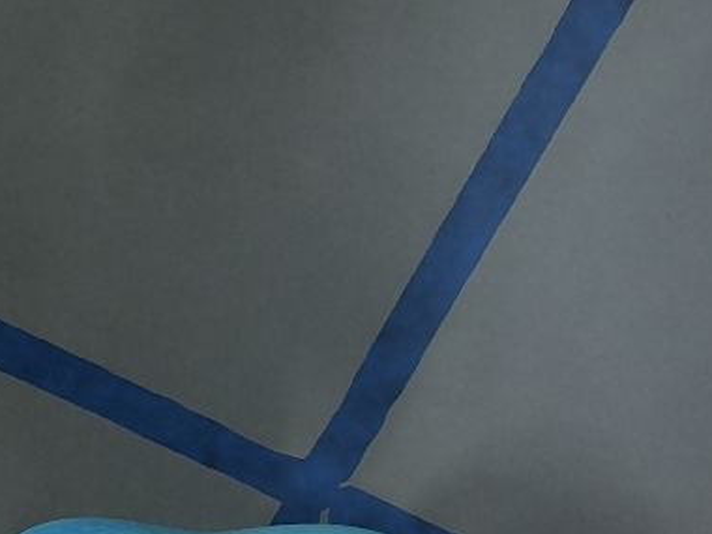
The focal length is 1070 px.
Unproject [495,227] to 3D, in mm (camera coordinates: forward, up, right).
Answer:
(204, 7, 26)

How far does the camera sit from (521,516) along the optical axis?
220mm

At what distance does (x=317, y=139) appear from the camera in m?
0.20

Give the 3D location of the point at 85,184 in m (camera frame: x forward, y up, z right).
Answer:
(0.199, 0.015, -0.050)

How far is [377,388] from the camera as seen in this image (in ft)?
0.69

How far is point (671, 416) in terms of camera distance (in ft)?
0.71

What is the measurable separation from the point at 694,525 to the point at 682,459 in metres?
0.01

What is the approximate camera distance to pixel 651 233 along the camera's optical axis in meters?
0.21

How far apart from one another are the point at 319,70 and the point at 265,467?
7.9 cm

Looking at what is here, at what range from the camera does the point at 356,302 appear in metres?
0.21

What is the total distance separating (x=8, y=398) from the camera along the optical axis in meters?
0.21

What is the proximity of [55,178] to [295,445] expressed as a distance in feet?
0.23

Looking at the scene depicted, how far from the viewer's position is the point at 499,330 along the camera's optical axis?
0.688 ft

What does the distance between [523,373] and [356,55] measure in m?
0.07

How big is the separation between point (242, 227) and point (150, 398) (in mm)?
39

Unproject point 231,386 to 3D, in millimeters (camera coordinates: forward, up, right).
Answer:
(210, -24, -25)

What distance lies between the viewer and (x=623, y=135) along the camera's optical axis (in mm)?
201
